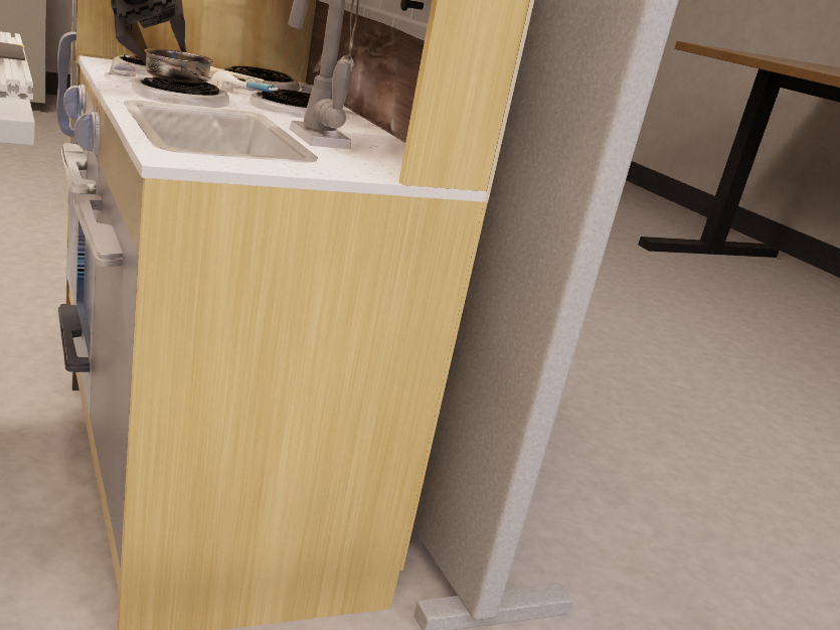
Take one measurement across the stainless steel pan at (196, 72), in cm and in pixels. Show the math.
Actual size ≈ 8.8 cm
Edges: (146, 61), (210, 70)
Apparent size = √((210 − 146)² + (70 − 61)²) = 65 px
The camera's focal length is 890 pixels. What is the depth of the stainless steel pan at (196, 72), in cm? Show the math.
Depth = focal length × actual size / apparent size = 890 × 8.8 / 65 = 120.5 cm
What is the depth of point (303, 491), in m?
1.115
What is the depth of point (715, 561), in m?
1.516
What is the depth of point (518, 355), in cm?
110.6
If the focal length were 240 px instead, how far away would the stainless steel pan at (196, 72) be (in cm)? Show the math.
Depth = focal length × actual size / apparent size = 240 × 8.8 / 65 = 32.5 cm
